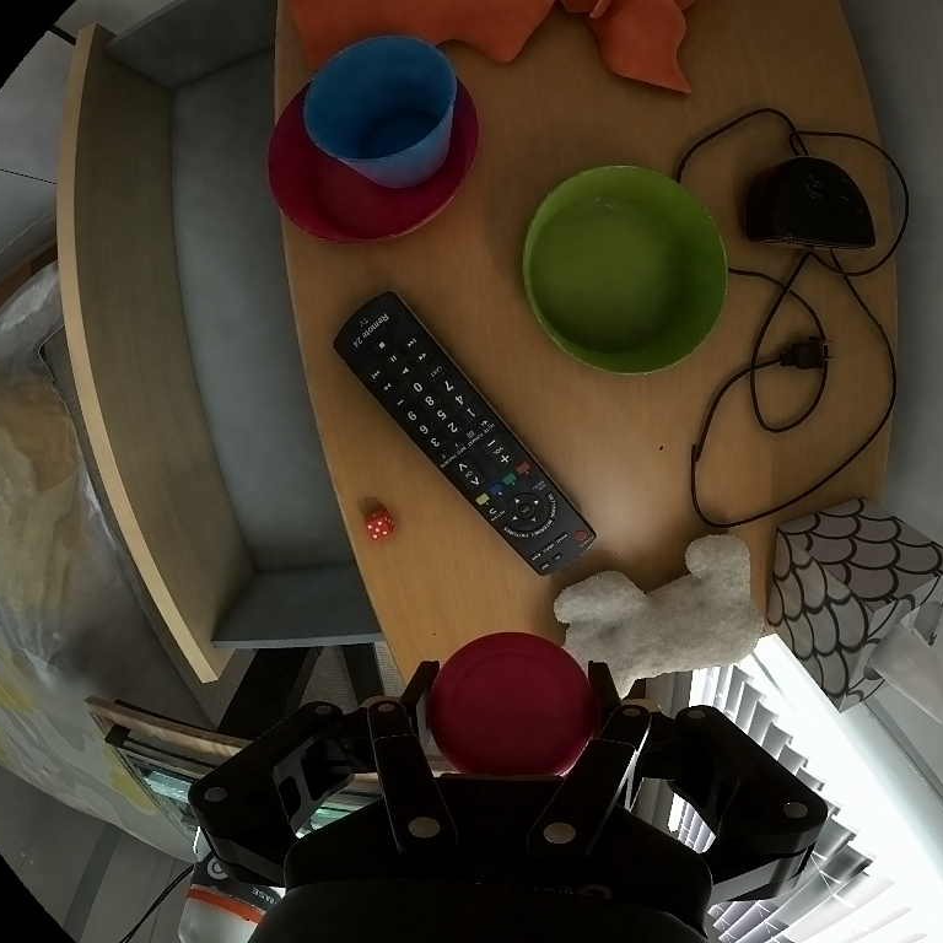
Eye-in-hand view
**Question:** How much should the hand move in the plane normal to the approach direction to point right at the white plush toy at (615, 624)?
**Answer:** 6.8 centimeters to the right, 3.1 centimeters down

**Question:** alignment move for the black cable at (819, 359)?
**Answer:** 21.9 centimeters to the right, 16.5 centimeters up

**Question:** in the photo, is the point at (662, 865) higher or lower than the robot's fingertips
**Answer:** lower

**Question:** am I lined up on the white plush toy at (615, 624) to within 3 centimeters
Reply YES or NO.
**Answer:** NO

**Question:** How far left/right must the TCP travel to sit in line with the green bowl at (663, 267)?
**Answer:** 9.2 centimeters to the right

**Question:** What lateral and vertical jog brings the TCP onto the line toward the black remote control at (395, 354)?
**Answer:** 7.1 centimeters to the left, 14.9 centimeters up

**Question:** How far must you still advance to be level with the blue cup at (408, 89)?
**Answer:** 2.3 centimeters

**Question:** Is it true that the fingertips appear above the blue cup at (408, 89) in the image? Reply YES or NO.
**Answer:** NO

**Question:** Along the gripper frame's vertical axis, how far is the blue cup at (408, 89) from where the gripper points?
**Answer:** 30.1 centimeters up

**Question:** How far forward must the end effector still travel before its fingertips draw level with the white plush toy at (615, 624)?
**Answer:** 14.9 centimeters

